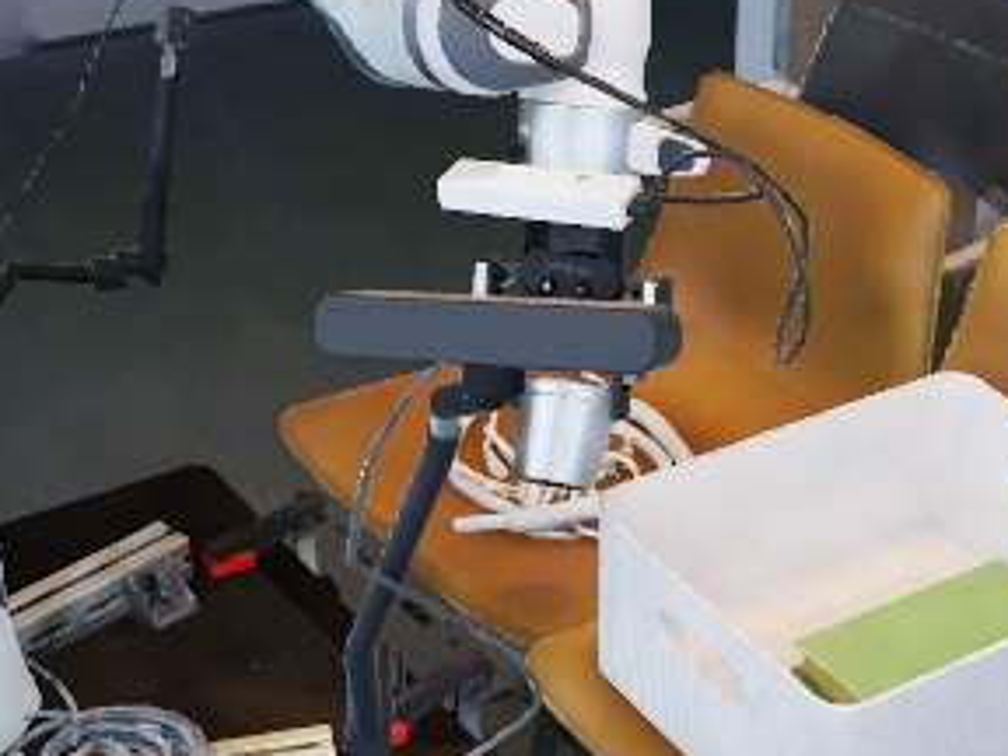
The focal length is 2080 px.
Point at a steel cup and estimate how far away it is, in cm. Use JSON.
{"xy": [551, 414], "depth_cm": 145.0}
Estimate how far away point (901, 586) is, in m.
1.740
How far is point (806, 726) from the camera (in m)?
1.382
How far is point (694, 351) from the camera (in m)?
2.080
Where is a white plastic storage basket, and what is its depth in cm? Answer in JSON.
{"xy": [855, 484], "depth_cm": 172.3}
